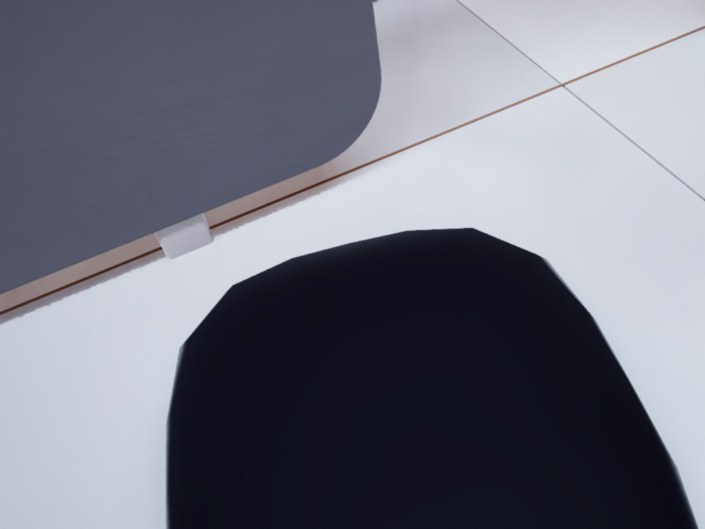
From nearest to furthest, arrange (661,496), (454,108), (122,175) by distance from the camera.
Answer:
1. (661,496)
2. (122,175)
3. (454,108)

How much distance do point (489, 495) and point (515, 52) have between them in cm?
27.6

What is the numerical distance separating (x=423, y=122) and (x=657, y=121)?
11.1 cm

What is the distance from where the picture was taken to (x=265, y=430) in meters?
0.167

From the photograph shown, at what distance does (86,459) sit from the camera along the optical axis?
0.232m

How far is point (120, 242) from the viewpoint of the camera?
10.64 inches

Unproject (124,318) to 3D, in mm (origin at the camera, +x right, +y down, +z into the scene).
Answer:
(-96, 23, 272)

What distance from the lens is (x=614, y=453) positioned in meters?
0.154

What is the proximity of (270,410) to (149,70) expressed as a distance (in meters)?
0.131

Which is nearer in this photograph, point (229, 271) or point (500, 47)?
point (229, 271)

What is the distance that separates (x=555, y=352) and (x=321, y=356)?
6.3 cm

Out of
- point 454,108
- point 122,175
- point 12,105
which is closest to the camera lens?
point 12,105

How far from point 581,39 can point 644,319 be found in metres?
0.188

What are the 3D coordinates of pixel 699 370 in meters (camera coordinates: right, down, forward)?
(0.120, 0.037, 0.223)

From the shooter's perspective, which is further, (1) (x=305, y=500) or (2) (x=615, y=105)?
(2) (x=615, y=105)

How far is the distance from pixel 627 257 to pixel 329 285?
5.23 inches

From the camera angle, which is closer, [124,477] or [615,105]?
[124,477]

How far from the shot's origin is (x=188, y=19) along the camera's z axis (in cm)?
22.0

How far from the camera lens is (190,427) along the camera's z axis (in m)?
0.176

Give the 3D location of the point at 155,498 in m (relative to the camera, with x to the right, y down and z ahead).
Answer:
(-0.067, 0.080, 0.219)

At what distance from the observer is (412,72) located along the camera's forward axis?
0.357 m

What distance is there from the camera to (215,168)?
0.265 metres

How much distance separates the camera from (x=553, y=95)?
0.328 meters
